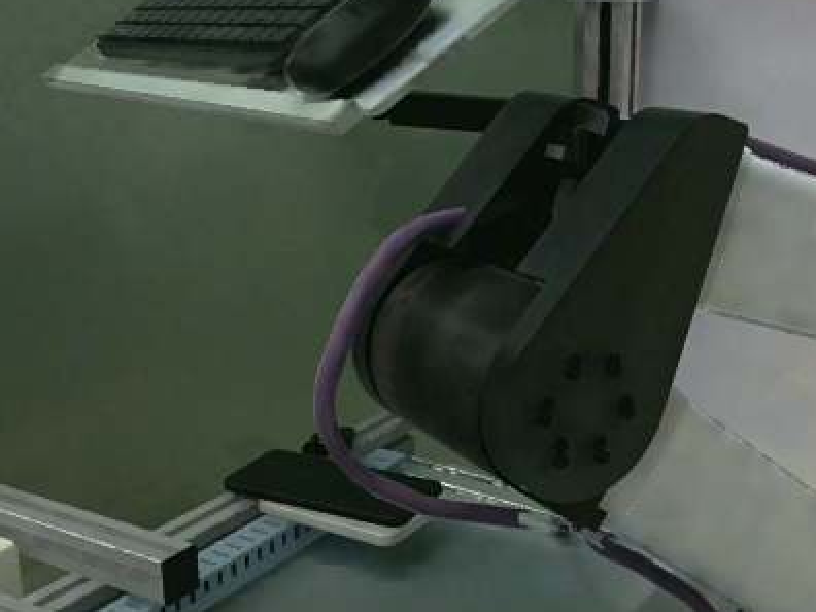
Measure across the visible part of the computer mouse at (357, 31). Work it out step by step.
Physical size ≈ 4.3 cm
Edge pixels: (336, 6), (380, 59)
Size in the image = √((380 - 336)² + (59 - 6)²) = 69 px
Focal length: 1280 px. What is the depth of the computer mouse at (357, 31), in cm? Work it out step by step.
Depth = focal length × physical size / size in the image = 1280 × 4.3 / 69 = 79.8 cm
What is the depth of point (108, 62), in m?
1.071
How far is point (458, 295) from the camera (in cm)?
40.2
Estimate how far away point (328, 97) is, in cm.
77.8
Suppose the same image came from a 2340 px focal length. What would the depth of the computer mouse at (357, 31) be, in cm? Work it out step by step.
Depth = focal length × physical size / size in the image = 2340 × 4.3 / 69 = 145.8 cm
